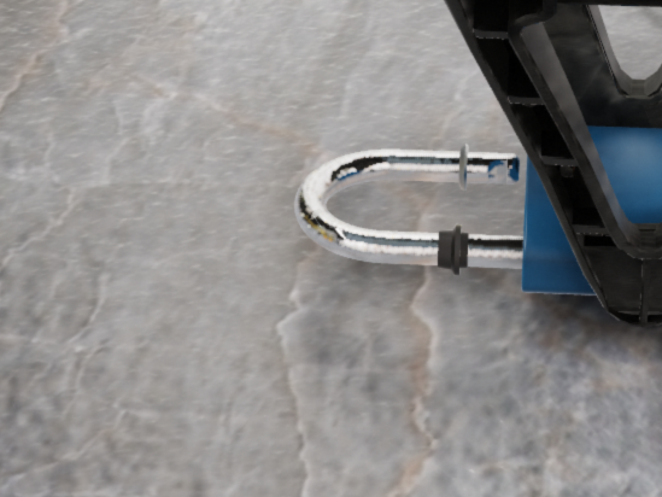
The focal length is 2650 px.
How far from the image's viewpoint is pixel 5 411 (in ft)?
1.358

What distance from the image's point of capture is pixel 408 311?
16.92 inches

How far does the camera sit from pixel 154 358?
0.423 metres

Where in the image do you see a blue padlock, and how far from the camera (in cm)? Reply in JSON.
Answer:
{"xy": [544, 269], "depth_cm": 41.2}

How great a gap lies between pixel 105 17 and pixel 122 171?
51 mm

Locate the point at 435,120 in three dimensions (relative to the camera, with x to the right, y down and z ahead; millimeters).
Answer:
(19, -23, 473)

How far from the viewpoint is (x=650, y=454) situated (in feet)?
1.312

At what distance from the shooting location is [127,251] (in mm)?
446

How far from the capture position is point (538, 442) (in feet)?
1.323

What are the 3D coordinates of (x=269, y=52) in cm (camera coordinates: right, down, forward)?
(-1.1, -3.6, 49.2)

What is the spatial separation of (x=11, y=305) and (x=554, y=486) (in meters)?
0.098

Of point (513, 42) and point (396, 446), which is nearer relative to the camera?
point (513, 42)

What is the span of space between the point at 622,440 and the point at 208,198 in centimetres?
9.3

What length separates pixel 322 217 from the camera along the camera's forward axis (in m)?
0.422

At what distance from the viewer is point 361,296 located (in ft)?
1.422

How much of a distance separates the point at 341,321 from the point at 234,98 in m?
0.068

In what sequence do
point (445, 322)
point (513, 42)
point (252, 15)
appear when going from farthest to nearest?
point (252, 15) > point (445, 322) > point (513, 42)

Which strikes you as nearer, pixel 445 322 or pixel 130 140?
pixel 445 322
